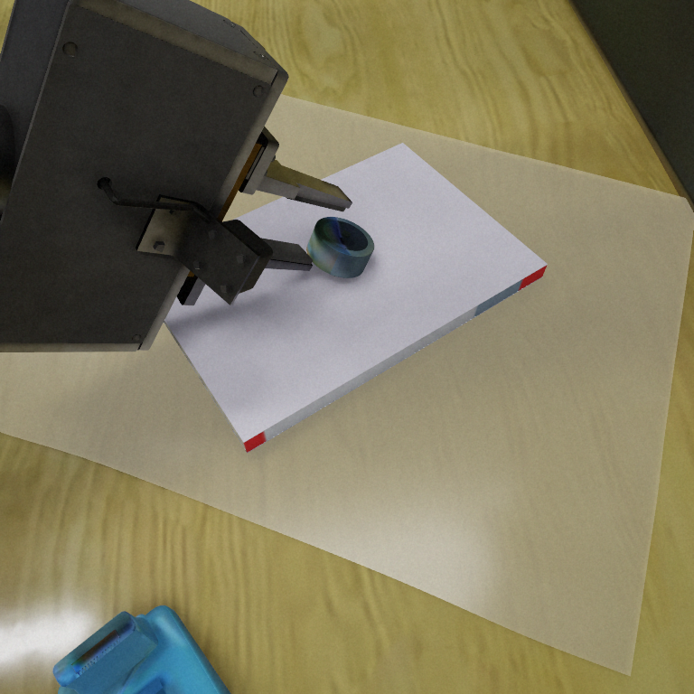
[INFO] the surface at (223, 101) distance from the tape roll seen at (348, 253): 13 cm.
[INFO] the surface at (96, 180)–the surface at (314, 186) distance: 12 cm.
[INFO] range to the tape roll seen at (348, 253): 35 cm.
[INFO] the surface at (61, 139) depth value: 21 cm.
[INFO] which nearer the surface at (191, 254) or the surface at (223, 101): The surface at (223, 101).
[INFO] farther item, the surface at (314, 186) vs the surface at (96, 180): The surface at (314, 186).
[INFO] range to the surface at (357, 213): 40 cm.
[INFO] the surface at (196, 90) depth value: 22 cm.
